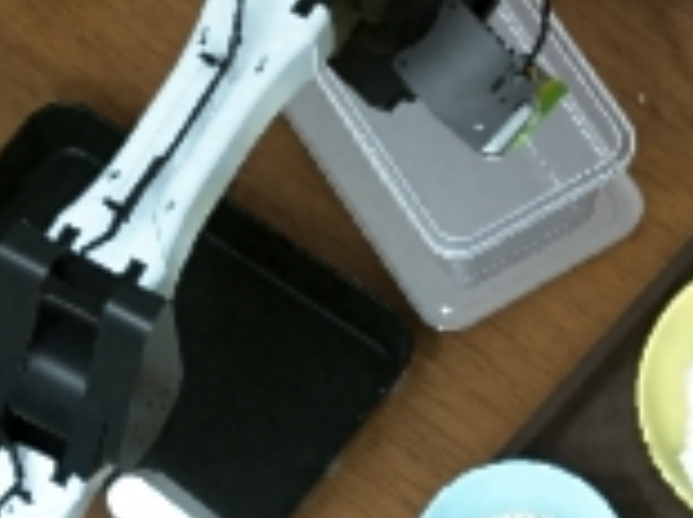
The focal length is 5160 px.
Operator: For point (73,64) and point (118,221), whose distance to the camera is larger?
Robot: Point (73,64)
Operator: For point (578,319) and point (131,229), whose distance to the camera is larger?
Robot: Point (578,319)
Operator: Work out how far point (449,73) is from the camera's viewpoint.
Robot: 2.79 metres
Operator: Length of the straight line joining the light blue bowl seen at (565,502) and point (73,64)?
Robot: 0.42 metres
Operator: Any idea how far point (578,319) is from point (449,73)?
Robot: 0.27 metres
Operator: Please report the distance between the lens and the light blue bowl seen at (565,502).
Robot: 2.94 metres
